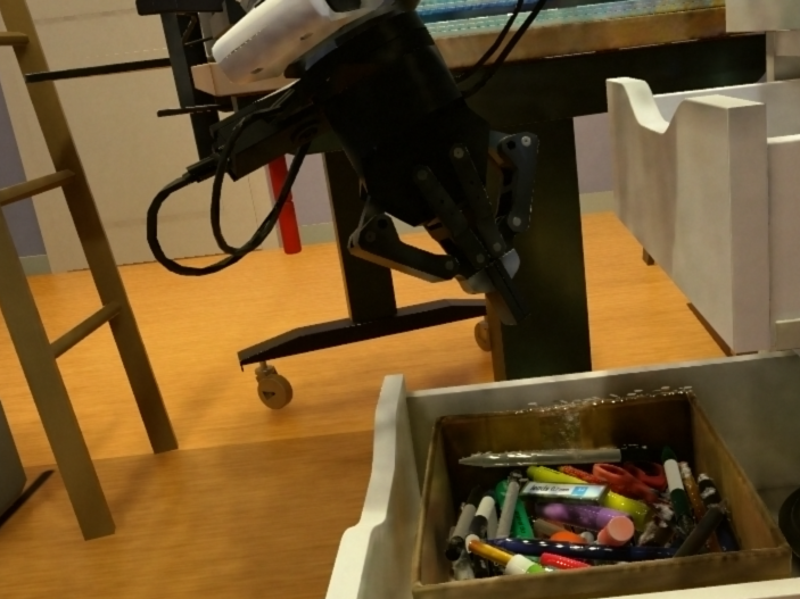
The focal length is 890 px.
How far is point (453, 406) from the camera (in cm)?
71.0
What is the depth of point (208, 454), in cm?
177.8
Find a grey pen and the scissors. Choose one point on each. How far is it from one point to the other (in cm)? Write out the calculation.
Grey pen: pixel (555, 457), depth ≈ 68.0 cm
Scissors: pixel (635, 477), depth ≈ 66.4 cm
Gap in the image plane ≈ 6.0 cm
Depth gap = 68.0 − 66.4 = 1.6 cm
Straight-line distance = √(gap in the image plane² + depth gap²) = √(6.0² + 1.6²) = 6.2 cm
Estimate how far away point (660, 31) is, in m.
0.896
